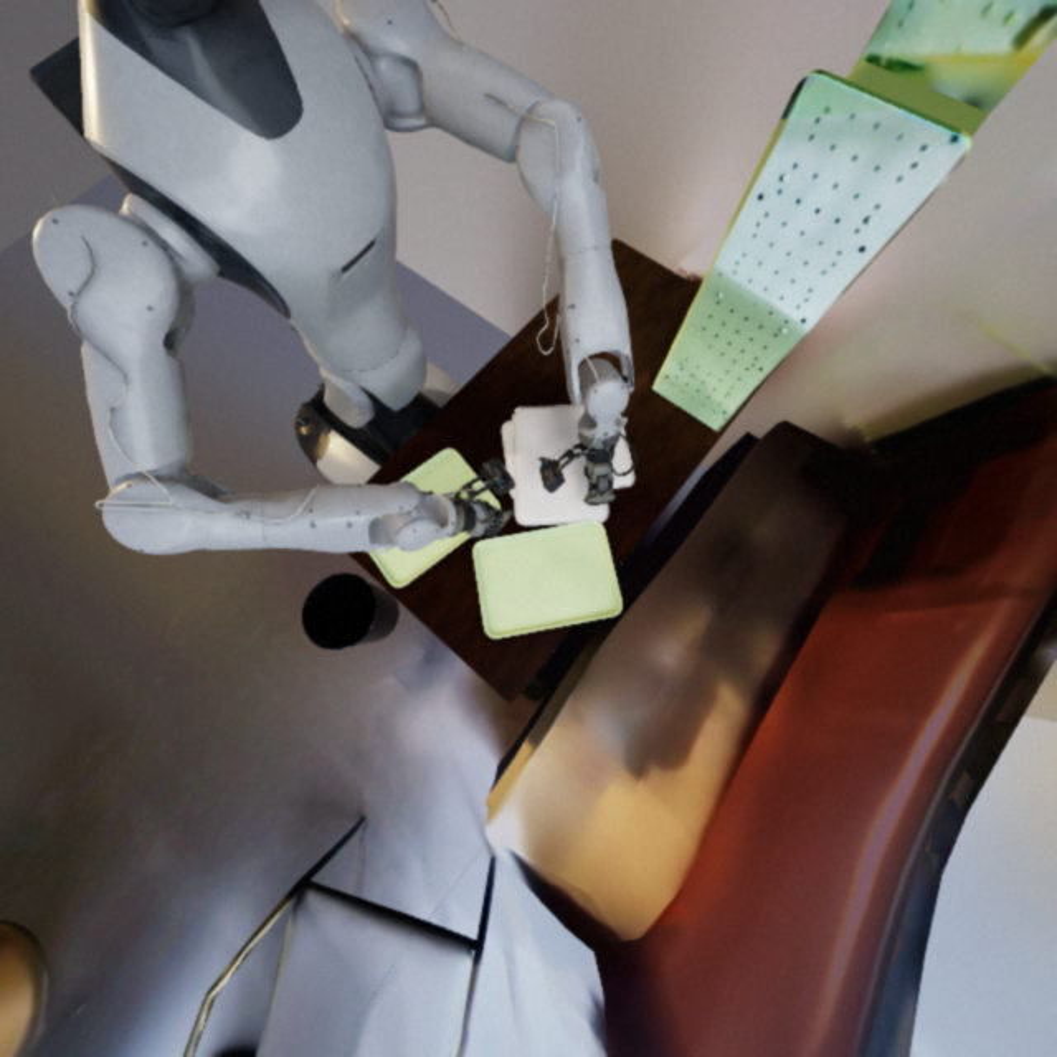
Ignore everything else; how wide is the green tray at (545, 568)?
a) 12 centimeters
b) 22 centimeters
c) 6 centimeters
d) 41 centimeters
b

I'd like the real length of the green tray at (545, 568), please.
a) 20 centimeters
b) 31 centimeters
b

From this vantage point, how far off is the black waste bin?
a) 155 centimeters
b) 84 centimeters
a

